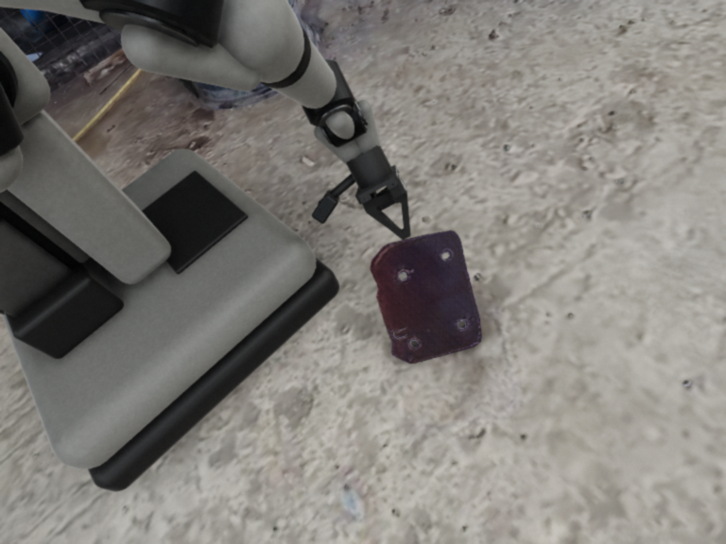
[request] Find the distance between the dark maroon metal plate near (405, 311) and the camera. Use cm. Use a full sentence.
[reply] The z-distance from the camera to the dark maroon metal plate near (405, 311) is 76.0 centimetres.
[request] Is it the point at (476, 396) or the point at (331, 308) that's closer to the camera? Use a full sentence.
[reply] The point at (476, 396) and the point at (331, 308) differ in depth, and the closer of them is the point at (476, 396).
[request] What's the camera's distance to the point at (342, 431) in cm? Use a full sentence.
[reply] Relative to the camera, the point at (342, 431) sits at a depth of 75.1 centimetres.
